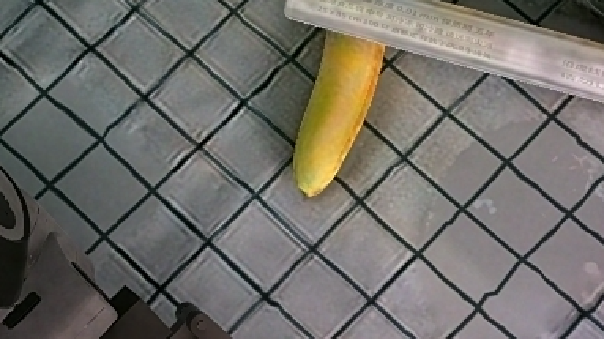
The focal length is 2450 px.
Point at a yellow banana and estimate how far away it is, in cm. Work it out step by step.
Location: (354, 68)
Edge pixels: (305, 109), (361, 124)
Span in the image = √((361 − 305)² + (124 − 109)²) = 58 px
Physical span ≈ 3.4 cm
Distance from the camera = focal length × physical span / span in the image = 2450 × 3.4 / 58 = 143.6 cm
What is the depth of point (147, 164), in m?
1.46
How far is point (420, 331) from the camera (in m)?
1.40
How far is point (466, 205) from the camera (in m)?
1.43
